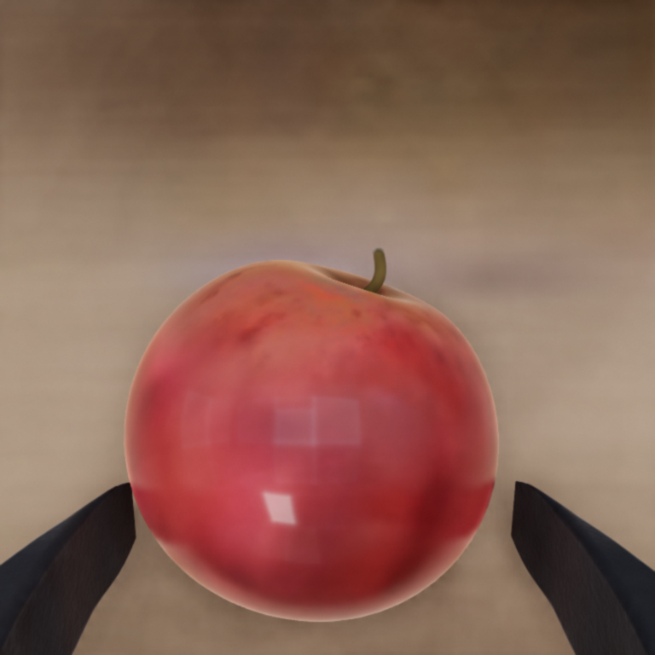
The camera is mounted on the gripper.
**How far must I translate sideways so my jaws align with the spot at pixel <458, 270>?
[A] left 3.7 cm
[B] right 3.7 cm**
[B]

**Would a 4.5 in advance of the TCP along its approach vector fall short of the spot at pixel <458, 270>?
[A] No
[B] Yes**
[A]

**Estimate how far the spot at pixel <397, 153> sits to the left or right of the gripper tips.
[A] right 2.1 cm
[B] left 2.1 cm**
[A]

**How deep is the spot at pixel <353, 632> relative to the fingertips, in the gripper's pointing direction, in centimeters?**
1.1 cm

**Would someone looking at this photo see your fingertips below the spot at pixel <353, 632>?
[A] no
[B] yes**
[A]

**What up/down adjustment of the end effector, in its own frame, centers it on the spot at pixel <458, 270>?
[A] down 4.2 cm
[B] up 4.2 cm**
[B]

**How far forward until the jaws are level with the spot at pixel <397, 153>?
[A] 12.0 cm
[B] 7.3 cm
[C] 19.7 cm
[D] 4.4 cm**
[B]

